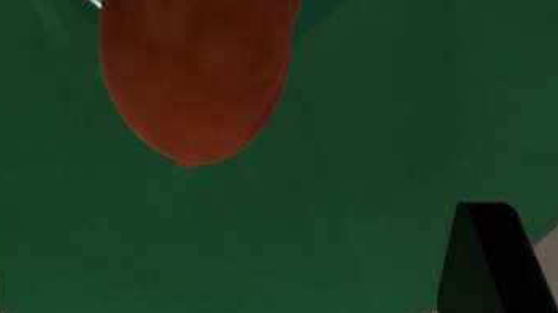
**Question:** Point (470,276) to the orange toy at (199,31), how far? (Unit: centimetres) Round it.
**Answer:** Roughly 6 cm in a straight line.

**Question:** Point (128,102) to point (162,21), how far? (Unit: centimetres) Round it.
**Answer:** Roughly 2 cm in a straight line.

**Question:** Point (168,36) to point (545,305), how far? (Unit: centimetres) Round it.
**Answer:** Roughly 8 cm in a straight line.

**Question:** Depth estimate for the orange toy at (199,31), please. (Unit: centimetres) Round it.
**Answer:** Around 14 cm.

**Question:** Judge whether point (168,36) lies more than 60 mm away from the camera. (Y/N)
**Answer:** Y

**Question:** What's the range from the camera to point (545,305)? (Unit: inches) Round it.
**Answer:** The depth is 4 in.

